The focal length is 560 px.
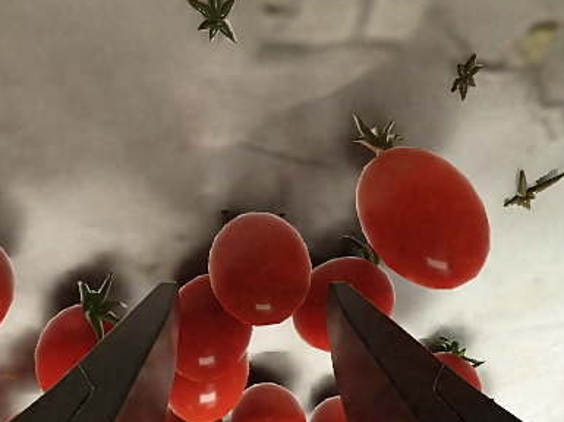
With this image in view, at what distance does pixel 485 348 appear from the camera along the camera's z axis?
0.687 feet

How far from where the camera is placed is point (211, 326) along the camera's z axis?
137mm

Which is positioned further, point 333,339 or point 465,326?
point 465,326

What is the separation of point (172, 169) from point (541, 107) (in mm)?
96

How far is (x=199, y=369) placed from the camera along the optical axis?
0.456ft

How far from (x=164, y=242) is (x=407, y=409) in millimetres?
81

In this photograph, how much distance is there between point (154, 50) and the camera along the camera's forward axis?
0.114 meters

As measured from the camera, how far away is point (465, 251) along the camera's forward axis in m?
0.120

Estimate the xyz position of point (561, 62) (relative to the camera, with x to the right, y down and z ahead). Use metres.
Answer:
(0.068, -0.037, 0.144)

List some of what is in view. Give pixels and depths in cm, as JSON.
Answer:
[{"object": "cherry tomato", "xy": [248, 274], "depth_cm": 12.4}]

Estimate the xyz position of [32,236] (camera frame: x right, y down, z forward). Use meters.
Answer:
(-0.061, 0.006, 0.132)

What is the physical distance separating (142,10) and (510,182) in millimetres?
111

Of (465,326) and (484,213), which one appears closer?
(484,213)

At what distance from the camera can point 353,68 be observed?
129 mm

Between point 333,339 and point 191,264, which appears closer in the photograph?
point 333,339

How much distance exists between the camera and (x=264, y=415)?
0.556 feet

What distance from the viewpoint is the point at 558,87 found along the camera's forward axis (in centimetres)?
14.8
